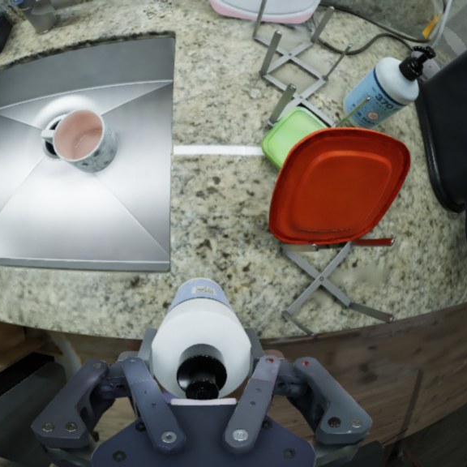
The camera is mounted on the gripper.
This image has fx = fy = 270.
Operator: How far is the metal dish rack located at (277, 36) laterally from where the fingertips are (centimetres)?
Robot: right: 9.4 cm
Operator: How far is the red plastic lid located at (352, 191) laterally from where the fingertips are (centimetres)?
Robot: right: 16.4 cm
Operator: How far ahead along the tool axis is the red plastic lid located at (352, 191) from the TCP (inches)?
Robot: 3.5 in
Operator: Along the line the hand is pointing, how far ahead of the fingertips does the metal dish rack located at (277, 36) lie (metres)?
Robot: 0.119 m
